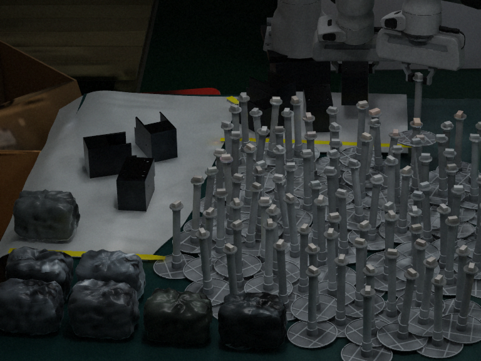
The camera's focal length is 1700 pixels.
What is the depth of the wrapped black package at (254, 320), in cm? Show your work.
Real span ≈ 13.3 cm
Opposite edges: (217, 320), (287, 320)
Span in the image = 287 - 217 = 70 px
Distance from the camera = focal length × real span / span in the image = 1700 × 13.3 / 70 = 323.0 cm
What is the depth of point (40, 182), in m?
3.822
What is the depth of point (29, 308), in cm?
323.5
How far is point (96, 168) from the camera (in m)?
3.797
